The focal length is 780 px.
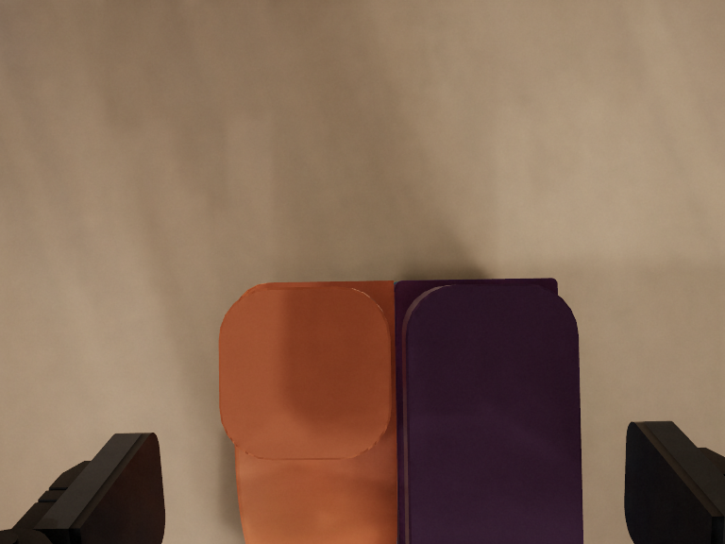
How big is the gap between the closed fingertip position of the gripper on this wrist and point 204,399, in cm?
9.4

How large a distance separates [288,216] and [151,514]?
110mm

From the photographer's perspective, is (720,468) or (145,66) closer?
(720,468)

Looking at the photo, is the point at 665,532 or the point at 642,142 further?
the point at 642,142

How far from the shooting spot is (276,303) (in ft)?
0.434

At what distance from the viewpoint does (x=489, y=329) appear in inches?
5.18

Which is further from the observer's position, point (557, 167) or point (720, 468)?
point (557, 167)

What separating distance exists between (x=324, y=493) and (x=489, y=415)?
41 millimetres

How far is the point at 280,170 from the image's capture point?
0.757ft

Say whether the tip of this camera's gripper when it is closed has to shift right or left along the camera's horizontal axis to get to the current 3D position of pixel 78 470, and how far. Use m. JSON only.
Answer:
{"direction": "left", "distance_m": 0.054}

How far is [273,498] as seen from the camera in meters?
0.153

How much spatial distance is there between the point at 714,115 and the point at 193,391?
0.565ft

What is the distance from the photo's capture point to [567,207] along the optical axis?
0.229 metres

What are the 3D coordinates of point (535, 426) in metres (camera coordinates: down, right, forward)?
(0.026, 0.029, 0.131)

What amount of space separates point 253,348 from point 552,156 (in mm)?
131

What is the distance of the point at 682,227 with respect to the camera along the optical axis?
22.8 cm

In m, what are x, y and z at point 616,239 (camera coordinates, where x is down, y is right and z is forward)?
(-0.009, 0.074, 0.229)

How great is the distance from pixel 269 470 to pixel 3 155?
14.0cm

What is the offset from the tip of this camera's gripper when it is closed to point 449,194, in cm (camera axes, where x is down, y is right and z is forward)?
(-5.9, 2.0, 7.9)

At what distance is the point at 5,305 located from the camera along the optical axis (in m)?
0.231

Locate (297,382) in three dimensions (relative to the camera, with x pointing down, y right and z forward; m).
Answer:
(0.018, -0.011, 0.132)

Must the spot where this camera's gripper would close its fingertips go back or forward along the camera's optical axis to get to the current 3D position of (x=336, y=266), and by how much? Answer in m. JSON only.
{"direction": "forward", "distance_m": 0.079}

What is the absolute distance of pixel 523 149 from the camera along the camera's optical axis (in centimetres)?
23.0

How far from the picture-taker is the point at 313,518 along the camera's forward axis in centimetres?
15.6

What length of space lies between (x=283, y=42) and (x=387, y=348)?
13.1 cm
